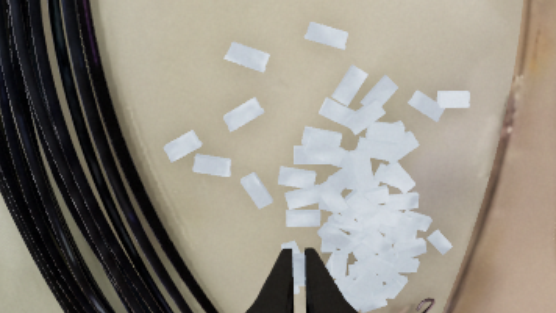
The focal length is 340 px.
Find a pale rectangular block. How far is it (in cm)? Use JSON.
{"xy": [288, 179], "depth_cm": 12.8}
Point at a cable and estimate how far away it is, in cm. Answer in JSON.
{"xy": [208, 307], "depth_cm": 15.0}
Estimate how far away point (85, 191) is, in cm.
12.0
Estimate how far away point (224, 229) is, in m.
0.140
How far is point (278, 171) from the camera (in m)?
0.131
